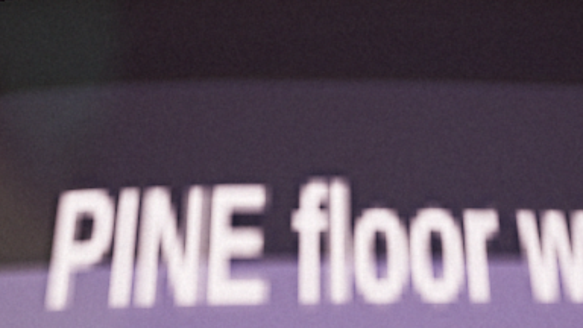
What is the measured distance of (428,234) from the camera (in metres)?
0.04

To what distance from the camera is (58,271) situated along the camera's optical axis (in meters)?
0.04

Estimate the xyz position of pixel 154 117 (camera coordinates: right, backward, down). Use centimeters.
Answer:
(-0.7, -4.2, -0.2)

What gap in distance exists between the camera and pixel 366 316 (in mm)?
37

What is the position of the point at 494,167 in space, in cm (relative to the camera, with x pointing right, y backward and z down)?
(1.0, -4.0, 0.0)

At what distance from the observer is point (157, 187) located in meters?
0.04

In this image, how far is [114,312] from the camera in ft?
0.12

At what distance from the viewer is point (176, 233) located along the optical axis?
0.04 meters

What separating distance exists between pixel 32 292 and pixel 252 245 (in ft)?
0.04

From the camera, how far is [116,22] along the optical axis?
4.5 cm

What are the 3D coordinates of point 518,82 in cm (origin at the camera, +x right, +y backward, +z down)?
(1.2, -4.2, -0.4)

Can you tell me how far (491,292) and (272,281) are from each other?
11mm

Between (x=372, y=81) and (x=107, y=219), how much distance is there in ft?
0.05

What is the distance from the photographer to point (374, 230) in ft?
0.13

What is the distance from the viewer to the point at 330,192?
0.04m
